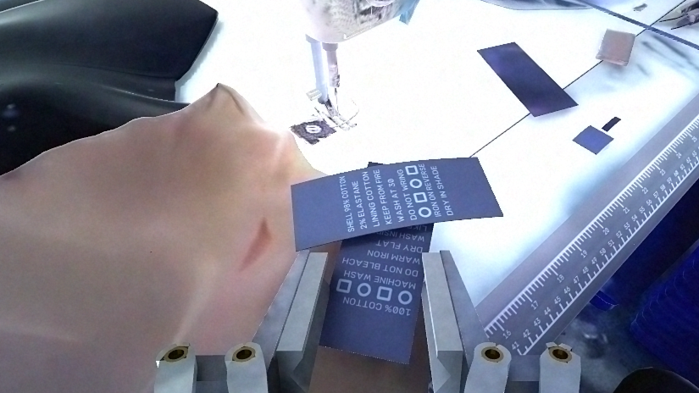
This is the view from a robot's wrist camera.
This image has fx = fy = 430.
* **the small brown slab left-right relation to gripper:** right
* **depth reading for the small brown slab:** 38.0cm
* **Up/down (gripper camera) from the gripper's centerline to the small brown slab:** up
